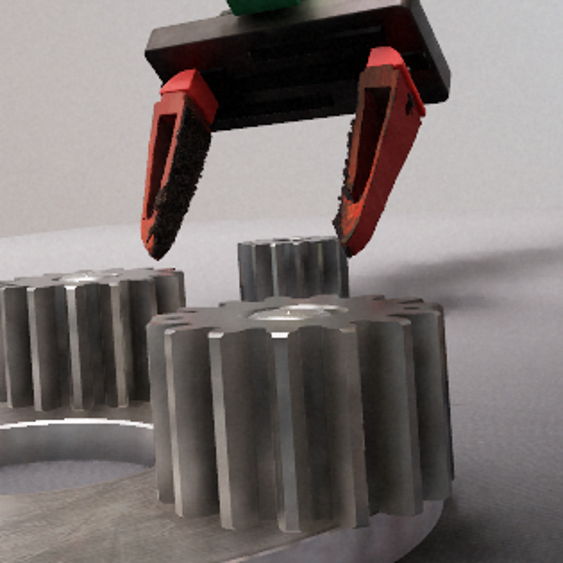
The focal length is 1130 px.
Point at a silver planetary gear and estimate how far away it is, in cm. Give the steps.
Pixel: (374, 435)
Edges: (151, 423), (450, 403)
Span in pixels = √((450 − 151)² + (423 − 403)²) = 300 px
Physical span ≈ 4.1 cm
Distance = focal length × physical span / span in pixels = 1130 × 4.1 / 300 = 15.4 cm
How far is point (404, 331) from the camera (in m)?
0.15
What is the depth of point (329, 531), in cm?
14.3
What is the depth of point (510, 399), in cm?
25.0
